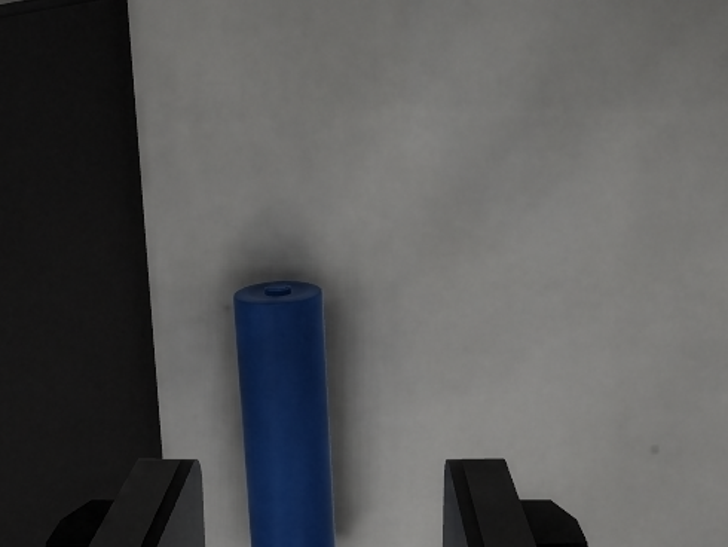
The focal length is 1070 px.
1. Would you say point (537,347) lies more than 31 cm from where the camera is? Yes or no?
No.
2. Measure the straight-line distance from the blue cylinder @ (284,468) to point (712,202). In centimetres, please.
8.5 cm.
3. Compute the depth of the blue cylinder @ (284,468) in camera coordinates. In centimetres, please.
17.5 cm.
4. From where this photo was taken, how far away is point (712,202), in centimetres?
18.0 cm.
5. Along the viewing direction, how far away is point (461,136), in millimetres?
177 mm.
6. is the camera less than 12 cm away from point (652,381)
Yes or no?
No.
